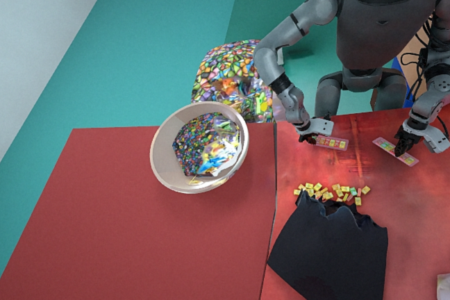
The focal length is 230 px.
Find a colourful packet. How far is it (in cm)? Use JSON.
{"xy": [205, 157], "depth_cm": 89.5}
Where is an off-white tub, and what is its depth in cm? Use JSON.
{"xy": [159, 161], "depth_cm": 91.9}
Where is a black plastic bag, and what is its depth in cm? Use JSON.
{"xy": [349, 268], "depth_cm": 60.3}
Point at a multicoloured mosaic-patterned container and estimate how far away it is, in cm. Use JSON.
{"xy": [237, 62], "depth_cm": 133.5}
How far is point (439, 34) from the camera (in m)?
0.585
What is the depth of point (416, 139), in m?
0.641
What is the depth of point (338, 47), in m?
0.686
